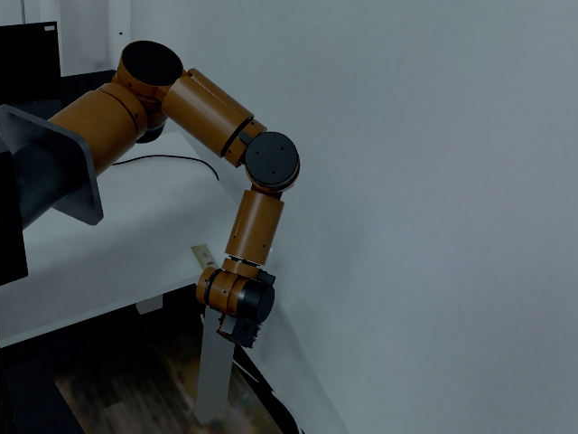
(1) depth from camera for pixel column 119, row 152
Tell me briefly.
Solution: Maybe 1.26 m.
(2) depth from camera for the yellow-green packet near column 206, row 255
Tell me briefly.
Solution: Maybe 1.72 m.
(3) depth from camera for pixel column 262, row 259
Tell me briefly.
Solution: Maybe 1.32 m.
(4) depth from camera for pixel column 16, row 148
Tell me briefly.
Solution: Maybe 1.20 m.
